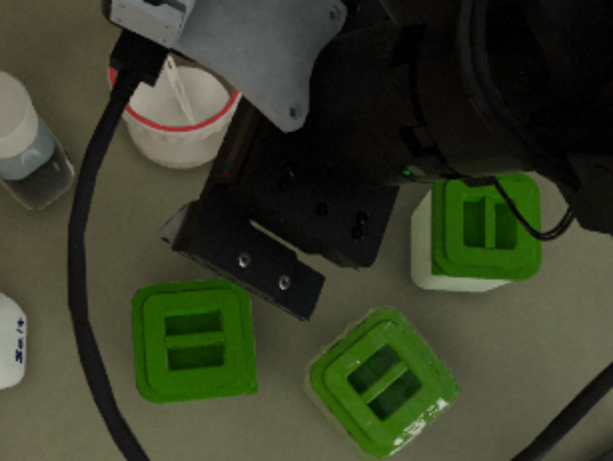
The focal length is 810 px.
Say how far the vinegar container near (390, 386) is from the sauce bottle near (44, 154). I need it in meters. It's about 0.254 m.
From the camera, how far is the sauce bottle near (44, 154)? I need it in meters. It's 0.502 m away.
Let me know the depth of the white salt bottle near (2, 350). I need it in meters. About 0.478 m from the camera.
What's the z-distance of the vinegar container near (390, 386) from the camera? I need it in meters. That's 0.482 m.
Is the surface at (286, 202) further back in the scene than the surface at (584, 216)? Yes
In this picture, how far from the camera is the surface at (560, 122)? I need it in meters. It's 0.186 m away.
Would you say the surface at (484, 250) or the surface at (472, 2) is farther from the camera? The surface at (484, 250), I'd say.
